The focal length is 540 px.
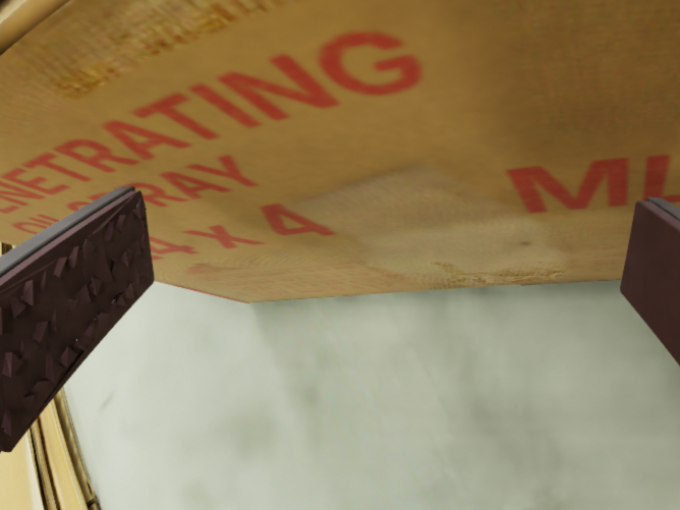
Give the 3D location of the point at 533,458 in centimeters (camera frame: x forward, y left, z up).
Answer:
(20.5, -8.2, -8.6)

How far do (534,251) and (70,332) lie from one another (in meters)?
0.138

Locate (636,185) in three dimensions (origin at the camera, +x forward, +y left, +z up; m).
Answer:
(0.105, -0.065, 0.017)

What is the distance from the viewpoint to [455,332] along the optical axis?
0.772 feet

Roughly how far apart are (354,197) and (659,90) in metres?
0.073

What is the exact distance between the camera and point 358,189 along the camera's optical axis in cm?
12.0

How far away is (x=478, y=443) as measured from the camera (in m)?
0.218

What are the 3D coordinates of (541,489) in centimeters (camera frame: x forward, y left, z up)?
(20.0, -8.4, -9.9)

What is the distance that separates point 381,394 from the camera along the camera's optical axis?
24.6 cm

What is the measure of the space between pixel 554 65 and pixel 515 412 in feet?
0.589

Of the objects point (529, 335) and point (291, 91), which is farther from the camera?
point (529, 335)

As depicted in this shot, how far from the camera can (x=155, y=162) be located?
0.106 m

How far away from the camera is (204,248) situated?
0.574 feet

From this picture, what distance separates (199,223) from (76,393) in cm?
28.8

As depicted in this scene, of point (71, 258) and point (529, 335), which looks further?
point (529, 335)

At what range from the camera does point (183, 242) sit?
168 millimetres

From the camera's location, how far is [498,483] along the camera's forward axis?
209mm

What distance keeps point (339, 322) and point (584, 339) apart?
4.67 inches

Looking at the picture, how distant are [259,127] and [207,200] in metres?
0.042

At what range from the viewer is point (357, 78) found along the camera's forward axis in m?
0.076
